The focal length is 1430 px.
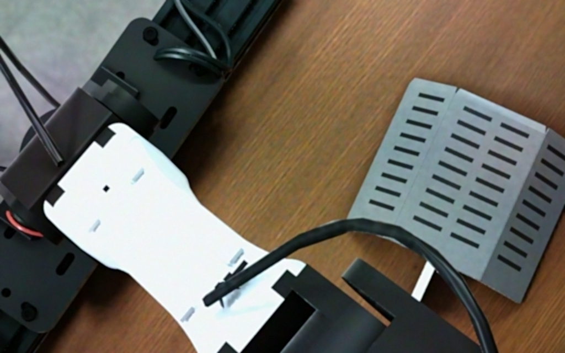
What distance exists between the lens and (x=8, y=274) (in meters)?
0.88

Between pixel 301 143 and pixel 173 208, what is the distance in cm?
26.7

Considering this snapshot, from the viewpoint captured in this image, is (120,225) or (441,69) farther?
(441,69)

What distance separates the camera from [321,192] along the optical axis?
92.2 centimetres

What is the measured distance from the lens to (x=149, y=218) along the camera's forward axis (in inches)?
26.53

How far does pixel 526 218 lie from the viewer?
891 millimetres

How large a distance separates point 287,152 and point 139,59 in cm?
11.3

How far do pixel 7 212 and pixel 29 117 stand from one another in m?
0.16

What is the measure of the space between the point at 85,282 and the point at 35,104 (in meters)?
0.81

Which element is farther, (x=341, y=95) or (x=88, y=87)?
(x=341, y=95)

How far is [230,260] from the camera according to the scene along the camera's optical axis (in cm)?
62.0

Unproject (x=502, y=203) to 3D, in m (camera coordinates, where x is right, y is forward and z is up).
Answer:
(0.136, 0.883, -0.016)

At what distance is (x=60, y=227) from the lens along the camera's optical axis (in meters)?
0.73

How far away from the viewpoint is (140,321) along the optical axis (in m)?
0.92

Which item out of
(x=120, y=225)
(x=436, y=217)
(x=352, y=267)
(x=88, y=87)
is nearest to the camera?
(x=352, y=267)

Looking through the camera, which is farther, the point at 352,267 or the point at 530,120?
the point at 530,120

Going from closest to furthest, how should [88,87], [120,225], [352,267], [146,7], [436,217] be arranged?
[352,267] < [120,225] < [88,87] < [436,217] < [146,7]

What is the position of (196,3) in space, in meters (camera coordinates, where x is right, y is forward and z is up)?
(-0.055, 0.925, 0.112)

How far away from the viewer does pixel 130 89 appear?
35.03 inches

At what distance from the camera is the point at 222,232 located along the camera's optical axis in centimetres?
64.1

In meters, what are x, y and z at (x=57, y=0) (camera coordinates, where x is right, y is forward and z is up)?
(-0.271, 1.722, 0.212)

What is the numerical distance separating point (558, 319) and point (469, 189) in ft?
0.33

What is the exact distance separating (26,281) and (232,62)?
0.19m
